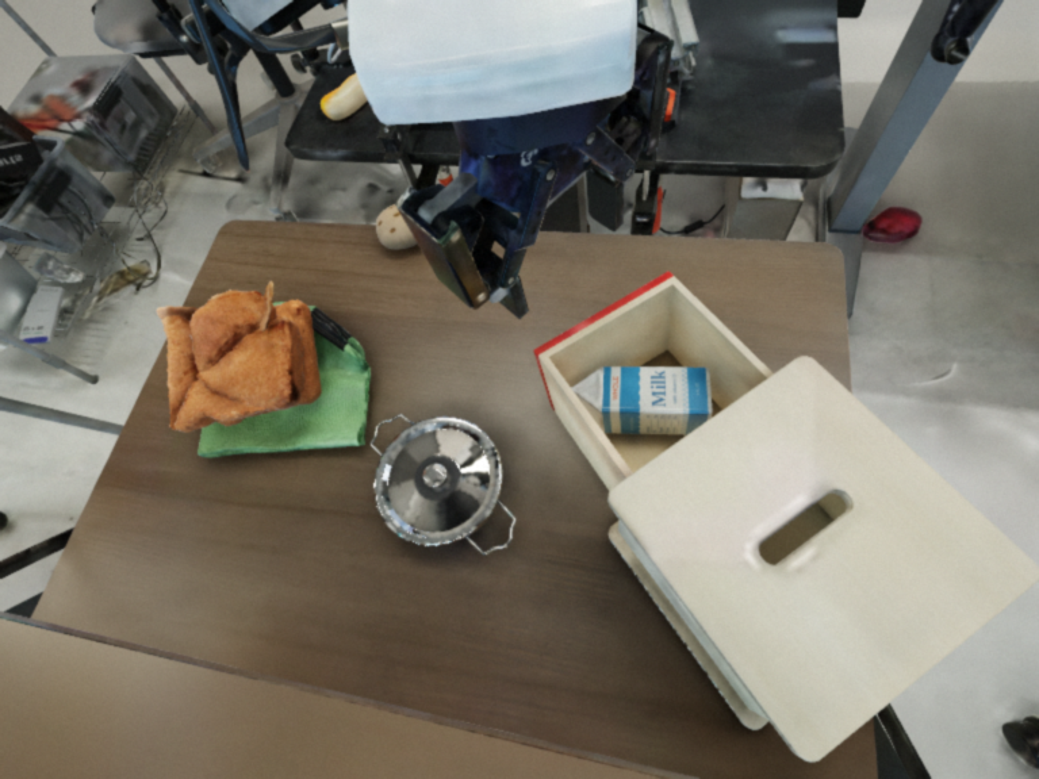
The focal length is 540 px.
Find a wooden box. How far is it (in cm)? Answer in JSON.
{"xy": [890, 579], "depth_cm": 26.6}
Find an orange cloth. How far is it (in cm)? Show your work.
Pixel: (238, 376)
Edges: (227, 290), (247, 416)
Span in pixels = sqrt((247 - 227)^2 + (416 - 290)^2) = 128 px
Real span: about 10.3 cm
Depth = focal length * real span / span in pixels = 540 * 10.3 / 128 = 43.5 cm
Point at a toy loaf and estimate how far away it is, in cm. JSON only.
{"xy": [344, 104], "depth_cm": 61.7}
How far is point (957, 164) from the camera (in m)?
1.32
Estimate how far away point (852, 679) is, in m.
0.25
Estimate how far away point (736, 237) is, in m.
1.25
